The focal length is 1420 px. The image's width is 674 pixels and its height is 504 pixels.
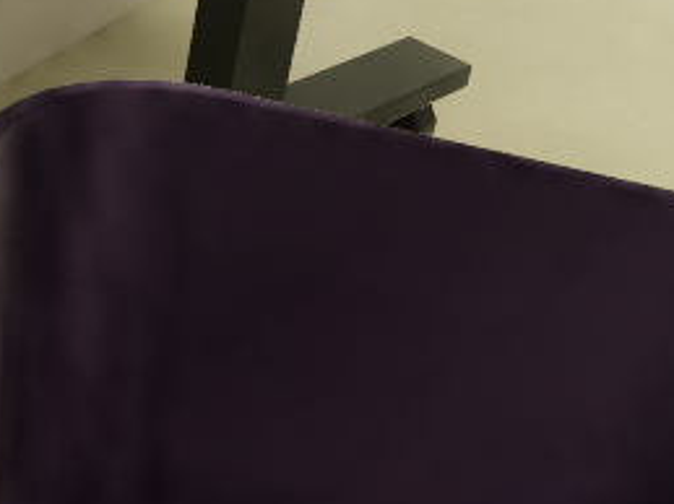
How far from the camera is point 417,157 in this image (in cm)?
38.9

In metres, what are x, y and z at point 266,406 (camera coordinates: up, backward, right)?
(-0.047, -0.429, -0.021)

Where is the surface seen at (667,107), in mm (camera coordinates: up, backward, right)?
(153, -1513, 351)

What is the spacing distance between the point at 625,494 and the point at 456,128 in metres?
0.946

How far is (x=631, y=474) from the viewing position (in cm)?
43.1

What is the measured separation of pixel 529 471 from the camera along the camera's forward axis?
1.427 feet

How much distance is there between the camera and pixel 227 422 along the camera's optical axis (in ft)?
1.420

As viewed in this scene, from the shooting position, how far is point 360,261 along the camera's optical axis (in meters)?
0.405

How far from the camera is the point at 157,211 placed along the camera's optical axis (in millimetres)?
399

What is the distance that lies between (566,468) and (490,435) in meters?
0.026

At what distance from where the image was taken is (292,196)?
1.301 feet

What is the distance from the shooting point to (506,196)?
39.3 cm

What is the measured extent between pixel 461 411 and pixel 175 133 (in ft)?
0.395

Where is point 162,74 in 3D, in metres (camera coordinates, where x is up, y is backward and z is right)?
(0.166, -1.327, -0.162)

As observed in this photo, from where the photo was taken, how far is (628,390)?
0.420 meters
